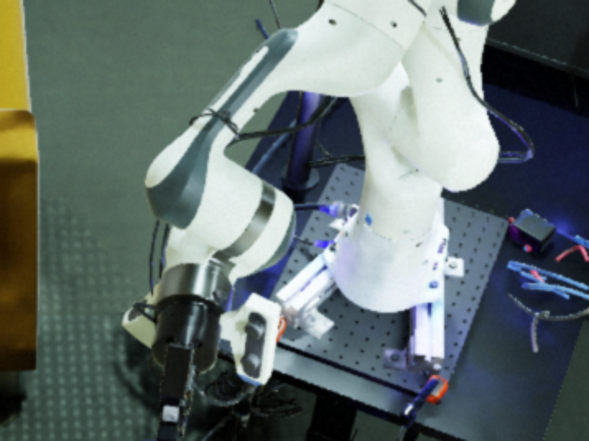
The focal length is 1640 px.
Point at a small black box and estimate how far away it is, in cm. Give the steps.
Location: (520, 227)
Endpoints: (514, 220), (549, 242)
Size in the image = √((549 - 514)² + (242 - 220)²) = 41 px
Actual size ≈ 6.6 cm
Distance from the camera = focal length · actual size / size in the image = 1640 · 6.6 / 41 = 264.0 cm
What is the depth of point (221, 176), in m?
1.83
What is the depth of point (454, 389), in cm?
245.2
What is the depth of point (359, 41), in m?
1.84
